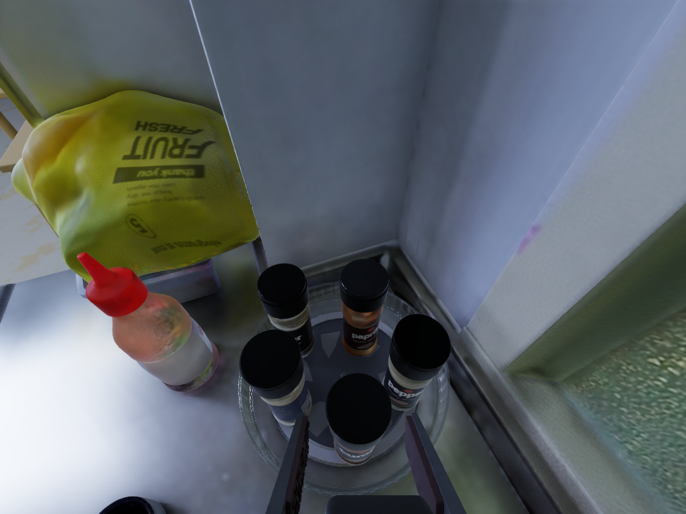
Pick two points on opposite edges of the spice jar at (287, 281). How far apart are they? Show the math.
True size ≈ 3.9 cm
Opposite edges: (258, 291), (304, 276)
Size in pixels = √((304 − 258)² + (291 − 276)²) = 48 px
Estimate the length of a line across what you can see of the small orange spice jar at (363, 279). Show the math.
True size ≈ 3.9 cm
Opposite edges: (340, 279), (388, 279)
Size in pixels = 388 − 340 = 48 px
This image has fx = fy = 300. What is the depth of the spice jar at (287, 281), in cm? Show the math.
Depth = focal length × true size / size in pixels = 300 × 3.9 / 48 = 24.4 cm
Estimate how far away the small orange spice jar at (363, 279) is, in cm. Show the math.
Depth = focal length × true size / size in pixels = 300 × 3.9 / 48 = 24.4 cm
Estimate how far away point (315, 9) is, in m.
0.190
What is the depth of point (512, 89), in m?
0.181
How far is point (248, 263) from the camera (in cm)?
42.2
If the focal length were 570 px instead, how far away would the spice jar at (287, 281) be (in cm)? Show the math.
Depth = focal length × true size / size in pixels = 570 × 3.9 / 48 = 46.3 cm
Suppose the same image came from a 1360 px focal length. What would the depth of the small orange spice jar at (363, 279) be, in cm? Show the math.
Depth = focal length × true size / size in pixels = 1360 × 3.9 / 48 = 110.5 cm
